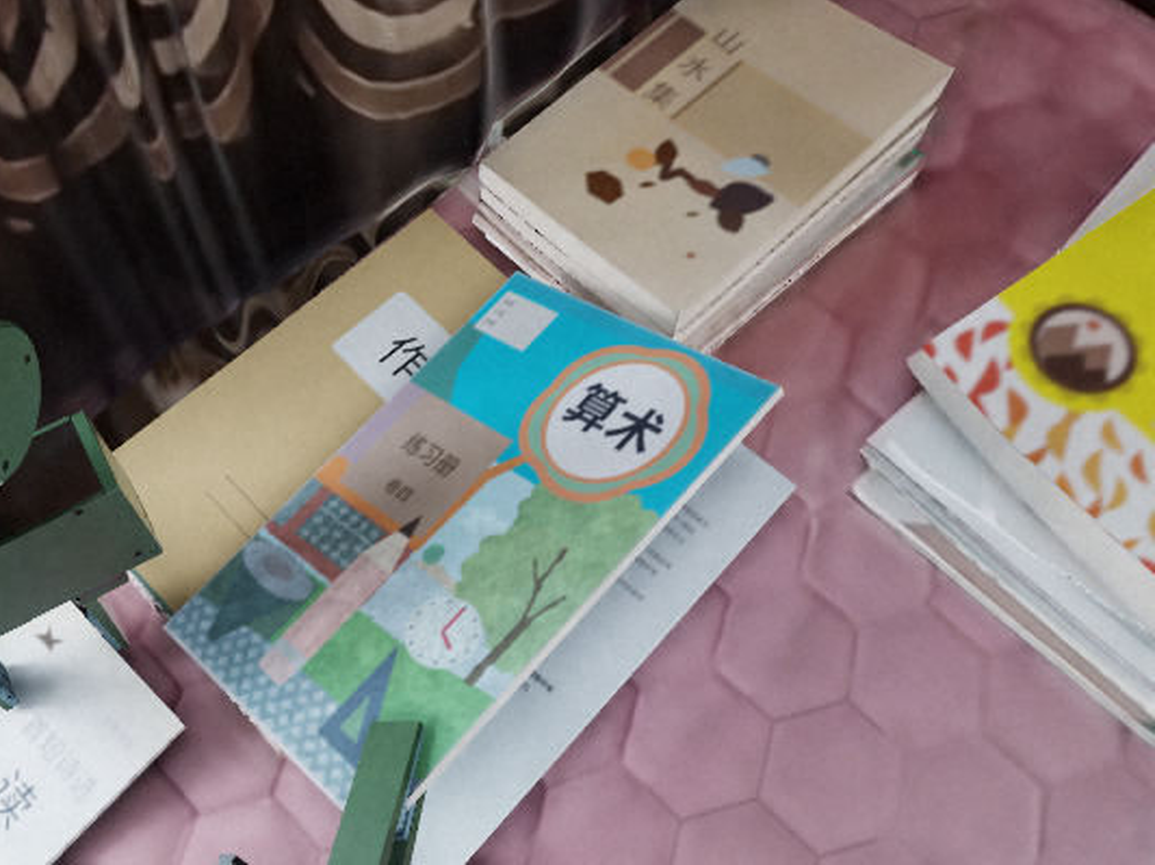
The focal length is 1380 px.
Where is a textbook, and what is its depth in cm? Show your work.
Pixel: (616, 471)
Edge pixels: (296, 762), (700, 351)
Apparent span = sqrt((700 - 296)^2 + (762 - 351)^2) = 576 px
Real span ≈ 26.5 cm
Distance from the camera = focal length * real span / apparent span = 1380 * 26.5 / 576 = 63.5 cm
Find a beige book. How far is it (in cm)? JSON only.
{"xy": [818, 213], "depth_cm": 74.2}
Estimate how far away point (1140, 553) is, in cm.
65.9
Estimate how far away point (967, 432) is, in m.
0.713
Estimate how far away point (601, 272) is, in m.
0.722
